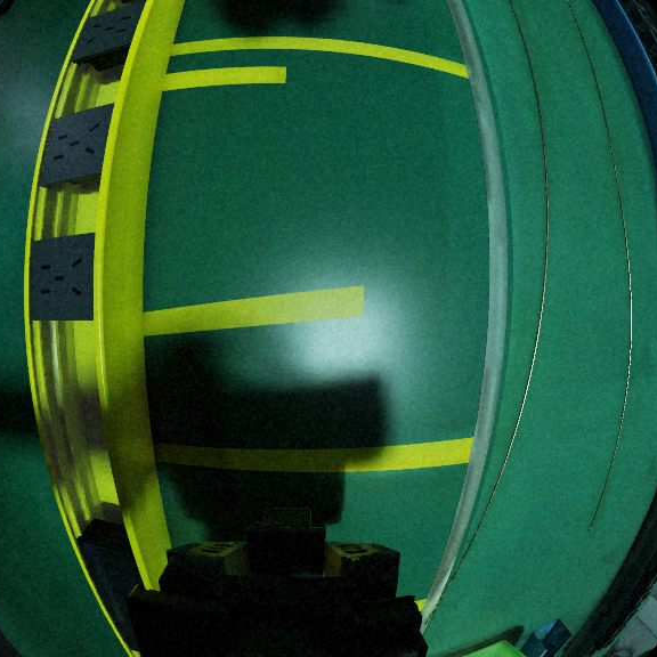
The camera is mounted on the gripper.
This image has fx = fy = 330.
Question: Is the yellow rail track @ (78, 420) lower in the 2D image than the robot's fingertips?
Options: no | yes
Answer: no

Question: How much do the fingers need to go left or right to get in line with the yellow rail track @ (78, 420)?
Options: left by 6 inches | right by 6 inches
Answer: left by 6 inches

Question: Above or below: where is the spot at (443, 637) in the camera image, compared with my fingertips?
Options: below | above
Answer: below

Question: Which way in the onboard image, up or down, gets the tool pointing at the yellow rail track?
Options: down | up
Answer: up

